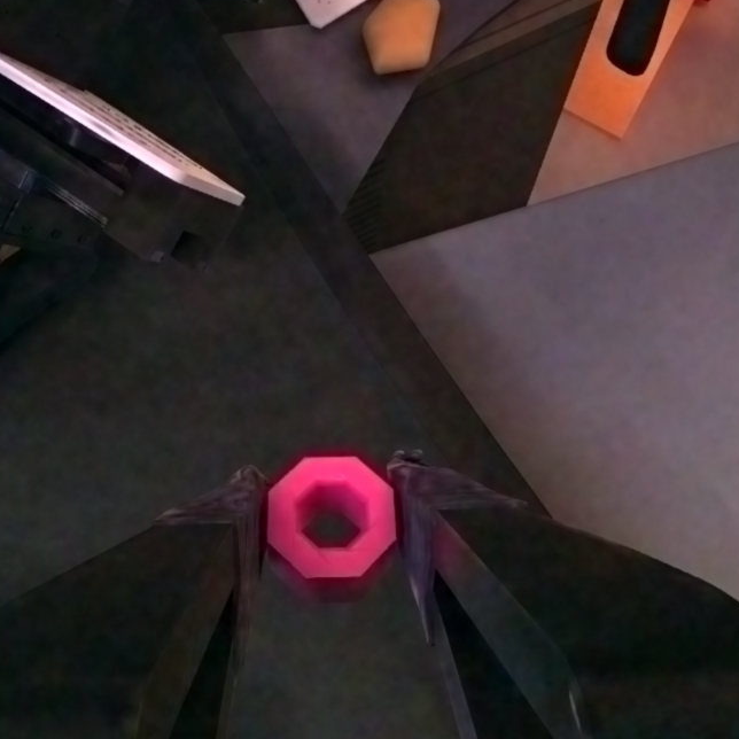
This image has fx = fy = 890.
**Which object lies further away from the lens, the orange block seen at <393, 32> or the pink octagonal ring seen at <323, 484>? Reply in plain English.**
Of the pair the orange block seen at <393, 32> and the pink octagonal ring seen at <323, 484>, the one farther out is the orange block.

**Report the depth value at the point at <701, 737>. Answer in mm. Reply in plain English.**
The distance between the lens and the point at <701, 737> is 73 millimeters.

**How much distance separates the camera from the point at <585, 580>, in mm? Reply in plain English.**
Relative to the camera, the point at <585, 580> sits at a depth of 93 millimeters.

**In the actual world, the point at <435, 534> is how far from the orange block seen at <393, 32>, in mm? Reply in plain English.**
Measured in 3D, the distance from the point at <435, 534> to the orange block seen at <393, 32> is 450 millimeters.

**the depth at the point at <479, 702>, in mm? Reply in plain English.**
Along the camera's viewing axis, the point at <479, 702> is 115 millimeters out.

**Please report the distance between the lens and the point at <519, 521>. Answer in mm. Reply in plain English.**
Looking through the camera, the point at <519, 521> is about 114 millimeters away.

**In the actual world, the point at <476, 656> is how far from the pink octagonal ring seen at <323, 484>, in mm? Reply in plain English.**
Going straight from the point at <476, 656> to the pink octagonal ring seen at <323, 484> covers 37 millimeters.

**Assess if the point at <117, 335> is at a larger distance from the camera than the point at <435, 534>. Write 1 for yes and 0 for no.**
1

